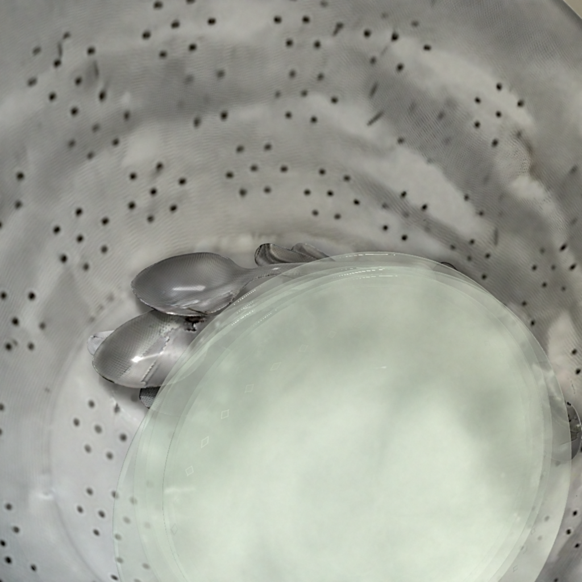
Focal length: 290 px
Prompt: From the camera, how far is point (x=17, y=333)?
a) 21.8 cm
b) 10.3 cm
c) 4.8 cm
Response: b) 10.3 cm

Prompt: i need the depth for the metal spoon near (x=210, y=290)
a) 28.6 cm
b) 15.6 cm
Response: b) 15.6 cm

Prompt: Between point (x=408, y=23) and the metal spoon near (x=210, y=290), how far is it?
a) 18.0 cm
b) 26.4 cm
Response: a) 18.0 cm

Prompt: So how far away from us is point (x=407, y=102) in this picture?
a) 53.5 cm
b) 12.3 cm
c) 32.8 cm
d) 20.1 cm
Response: b) 12.3 cm

